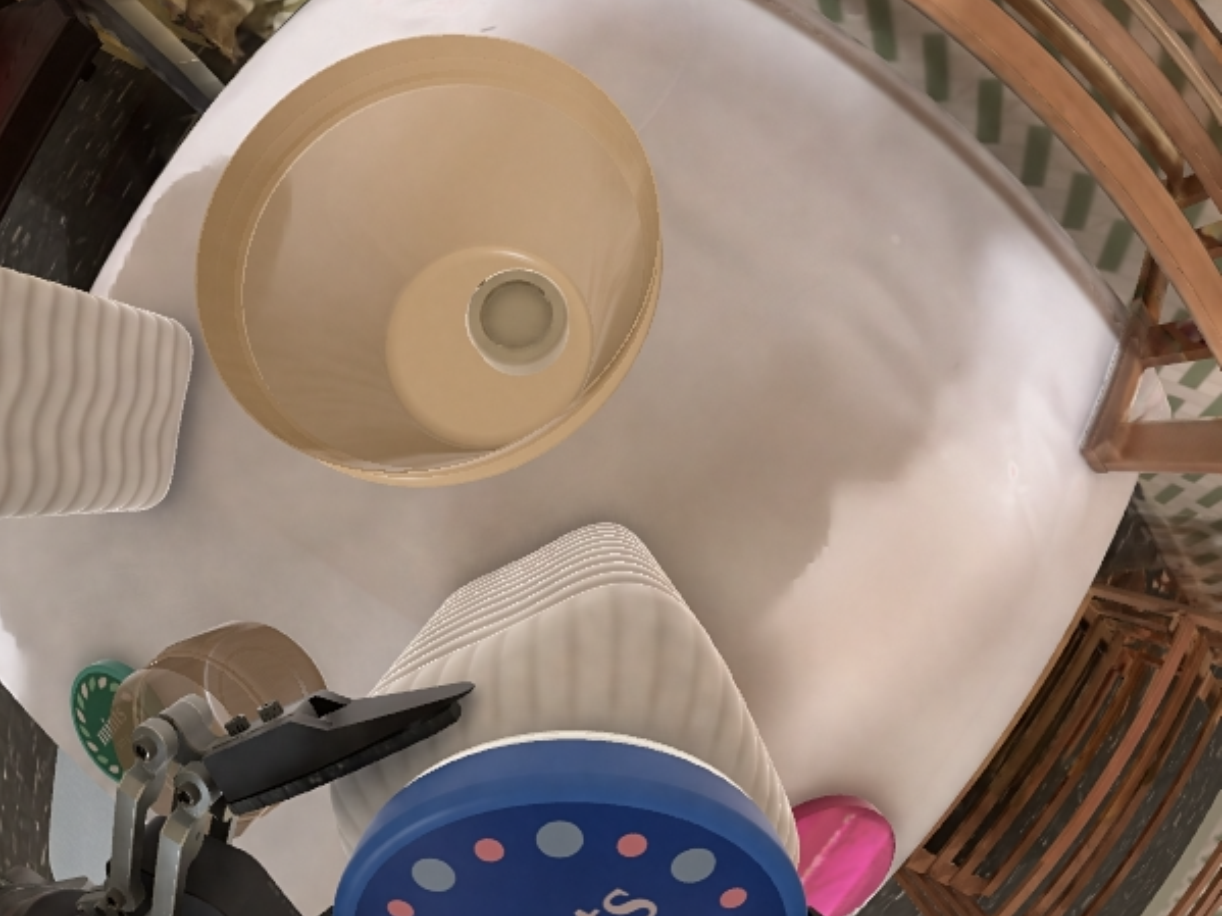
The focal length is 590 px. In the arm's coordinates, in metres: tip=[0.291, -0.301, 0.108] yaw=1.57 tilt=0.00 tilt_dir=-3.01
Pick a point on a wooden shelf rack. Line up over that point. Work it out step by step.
Wooden shelf rack: at (959, 3)
Going straight down, the gripper lands at: (570, 642)
Error right in the image ≈ 0.145 m
Error up in the image ≈ 0.261 m
Image right, in the arm's axes = (cos(yaw), sin(yaw)) = (cos(1.57), sin(1.57)) = (0.001, 1.000)
Image up, in the arm's axes = (-sin(yaw), cos(yaw)) = (-1.000, 0.001)
Move = error right × image right + error up × image up = 0.145 × (0.001, 1.000) + 0.261 × (-1.000, 0.001) = (-0.261, 0.145) m
Goal = tip + move = (0.291, -0.301) + (-0.261, 0.145) = (0.030, -0.156) m
Distance to move = √((-0.261)² + 0.145²) = 0.299 m
Lined up already (within 0.02 m)? 0.299 ≥ 0.02, so no
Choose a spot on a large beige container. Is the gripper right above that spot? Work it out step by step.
Large beige container: at (411, 174)
Going straight down, the gripper lands at: (570, 642)
Error right in the image ≈ -0.061 m
Error up in the image ≈ 0.201 m
Image right, in the arm's axes = (cos(yaw), sin(yaw)) = (cos(1.57), sin(1.57)) = (0.001, 1.000)
Image up, in the arm's axes = (-sin(yaw), cos(yaw)) = (-1.000, 0.001)
Move = error right × image right + error up × image up = -0.061 × (0.001, 1.000) + 0.201 × (-1.000, 0.001) = (-0.201, -0.061) m
Goal = tip + move = (0.291, -0.301) + (-0.201, -0.061) = (0.090, -0.362) m
Distance to move = √((-0.201)² + (-0.061)²) = 0.210 m
Lined up (within 0.02 m)? 0.210 ≥ 0.02, so no
